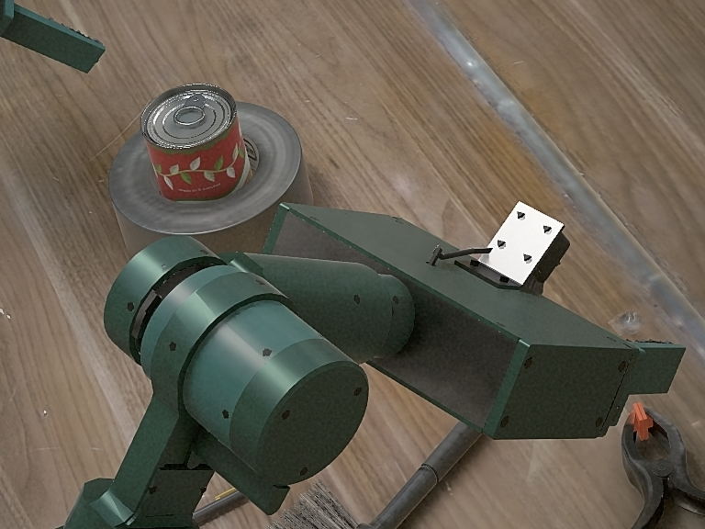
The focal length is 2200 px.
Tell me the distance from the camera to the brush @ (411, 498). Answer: Maybe 1.36 m.
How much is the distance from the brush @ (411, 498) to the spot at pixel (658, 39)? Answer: ~0.47 m
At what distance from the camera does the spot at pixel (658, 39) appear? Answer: Around 1.66 m.
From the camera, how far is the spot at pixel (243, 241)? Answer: I'd estimate 1.52 m.
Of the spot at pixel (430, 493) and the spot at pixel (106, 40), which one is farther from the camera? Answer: The spot at pixel (106, 40) sits farther back.
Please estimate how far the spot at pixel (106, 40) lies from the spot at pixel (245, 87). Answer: roughly 0.14 m
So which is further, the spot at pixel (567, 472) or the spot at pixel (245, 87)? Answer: The spot at pixel (245, 87), I'd say.
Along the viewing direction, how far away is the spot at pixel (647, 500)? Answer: Looks like 1.32 m.
